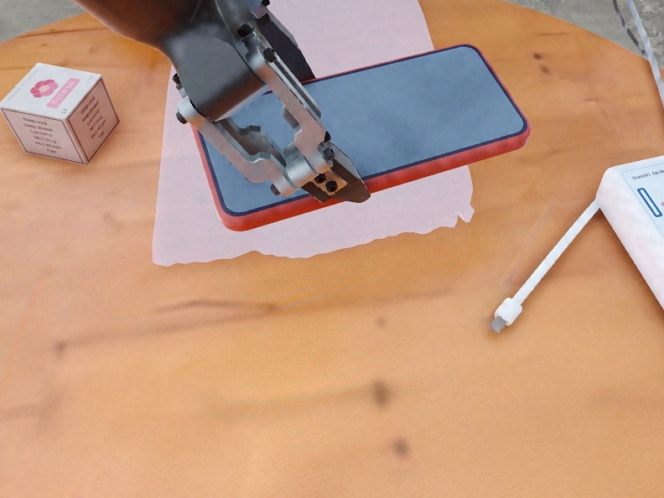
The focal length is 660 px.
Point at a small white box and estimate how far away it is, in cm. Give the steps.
Position in the image: (61, 131)
Edges: (50, 157), (67, 68)
Apparent size = √((67 − 50)² + (157 − 68)²) = 91 px
True size ≈ 5.8 cm
Distance from the camera = focal length × true size / apparent size = 660 × 5.8 / 91 = 42.1 cm
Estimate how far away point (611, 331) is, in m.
0.364
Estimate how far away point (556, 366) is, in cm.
34.9
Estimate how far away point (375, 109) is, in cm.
34.9
